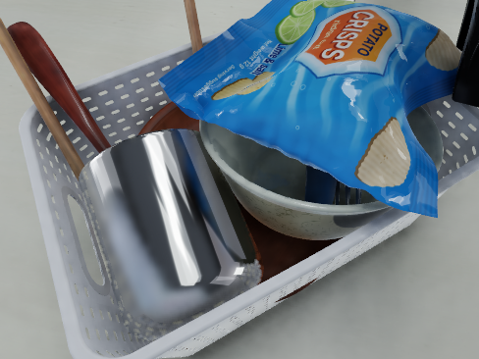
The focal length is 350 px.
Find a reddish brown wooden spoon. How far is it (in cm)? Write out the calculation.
Position in the image: (35, 59)
Opposite edges: (49, 93), (69, 79)
Apparent span = √((69 - 49)² + (93 - 79)²) = 24 px
Real span ≈ 1.2 cm
Depth = focal length · real span / apparent span = 350 · 1.2 / 24 = 17.5 cm
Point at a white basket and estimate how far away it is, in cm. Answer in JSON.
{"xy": [70, 314], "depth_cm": 12.9}
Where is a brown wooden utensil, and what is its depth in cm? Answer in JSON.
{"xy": [189, 14], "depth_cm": 20.5}
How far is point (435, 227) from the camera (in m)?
0.24
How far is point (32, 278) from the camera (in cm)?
22.6
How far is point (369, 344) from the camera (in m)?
0.20
